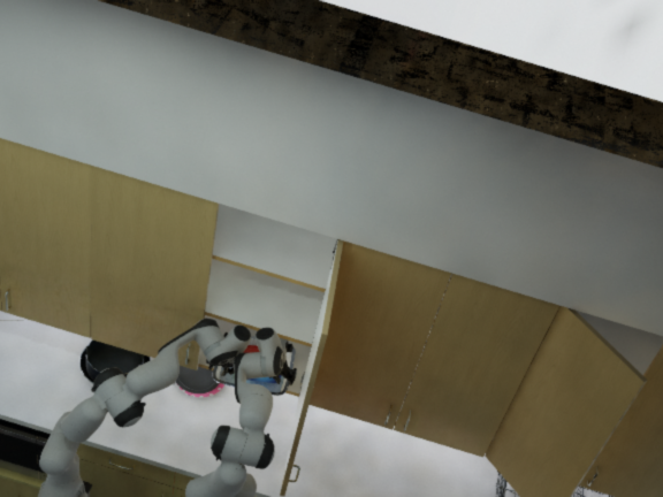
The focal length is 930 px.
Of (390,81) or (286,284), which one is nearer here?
(390,81)

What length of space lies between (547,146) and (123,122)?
134.9cm

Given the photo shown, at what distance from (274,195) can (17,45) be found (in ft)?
3.02

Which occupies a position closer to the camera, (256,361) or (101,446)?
(256,361)

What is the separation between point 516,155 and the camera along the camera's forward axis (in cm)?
277.4

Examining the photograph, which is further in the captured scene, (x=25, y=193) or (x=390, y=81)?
(x=25, y=193)

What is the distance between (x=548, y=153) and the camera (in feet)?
9.00

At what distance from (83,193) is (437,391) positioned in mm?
1493

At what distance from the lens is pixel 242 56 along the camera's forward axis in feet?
9.12

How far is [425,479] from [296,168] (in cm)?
169.0

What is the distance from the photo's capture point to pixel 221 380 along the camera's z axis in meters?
3.77

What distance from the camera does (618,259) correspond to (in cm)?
293.2

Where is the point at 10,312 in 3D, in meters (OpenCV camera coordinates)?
(-1.298, 0.259, 3.849)

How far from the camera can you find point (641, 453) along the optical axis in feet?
11.53

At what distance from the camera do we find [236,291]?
3.72 meters

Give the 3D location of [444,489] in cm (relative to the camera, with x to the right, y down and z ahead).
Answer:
(48.7, 103.6, 399.5)

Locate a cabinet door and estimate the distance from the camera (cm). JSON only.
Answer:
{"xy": [477, 369], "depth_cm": 342.5}

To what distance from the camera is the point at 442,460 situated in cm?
410.0
